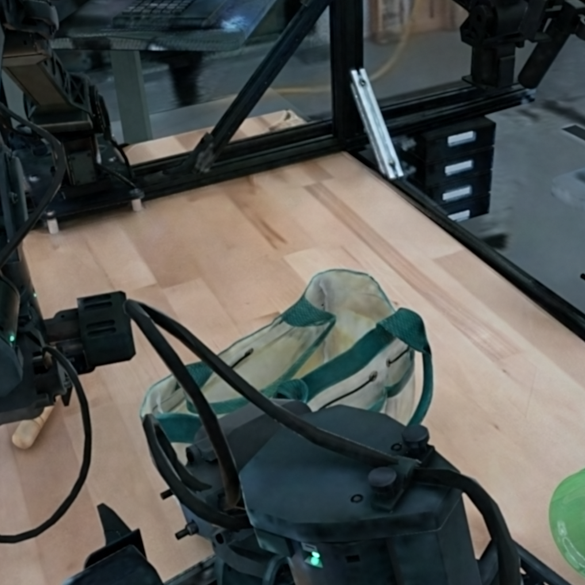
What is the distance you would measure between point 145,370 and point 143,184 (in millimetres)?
348

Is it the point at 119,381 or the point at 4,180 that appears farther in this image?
the point at 119,381

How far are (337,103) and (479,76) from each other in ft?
0.81

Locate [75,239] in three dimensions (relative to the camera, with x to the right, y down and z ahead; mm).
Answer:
(-259, -64, 1033)

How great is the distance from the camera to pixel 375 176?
112.7 centimetres

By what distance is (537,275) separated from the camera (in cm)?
244.0

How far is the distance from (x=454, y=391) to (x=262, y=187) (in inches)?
17.81

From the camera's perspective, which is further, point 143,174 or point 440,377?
point 143,174

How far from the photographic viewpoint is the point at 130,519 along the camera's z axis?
0.67 metres

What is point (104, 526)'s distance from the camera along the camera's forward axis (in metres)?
0.43

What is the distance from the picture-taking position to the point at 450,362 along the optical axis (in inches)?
31.61

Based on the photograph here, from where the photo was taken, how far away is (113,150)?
1180 mm

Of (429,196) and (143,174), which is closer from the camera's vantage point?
(143,174)

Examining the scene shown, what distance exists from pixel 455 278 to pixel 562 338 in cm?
13.9

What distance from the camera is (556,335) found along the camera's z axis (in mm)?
827

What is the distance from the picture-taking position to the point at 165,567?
2.053 ft

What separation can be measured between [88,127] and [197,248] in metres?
0.19

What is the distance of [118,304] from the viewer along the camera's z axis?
69.0 centimetres

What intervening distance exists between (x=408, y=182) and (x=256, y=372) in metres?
0.69

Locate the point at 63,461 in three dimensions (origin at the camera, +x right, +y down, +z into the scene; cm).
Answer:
(-19.0, 14.0, 72.2)

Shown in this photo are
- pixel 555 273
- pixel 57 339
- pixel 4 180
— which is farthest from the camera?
pixel 555 273

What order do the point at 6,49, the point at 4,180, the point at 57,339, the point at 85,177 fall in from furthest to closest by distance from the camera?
the point at 85,177, the point at 6,49, the point at 57,339, the point at 4,180

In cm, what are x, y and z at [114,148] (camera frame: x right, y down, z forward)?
(-24.3, -19.6, 118.4)
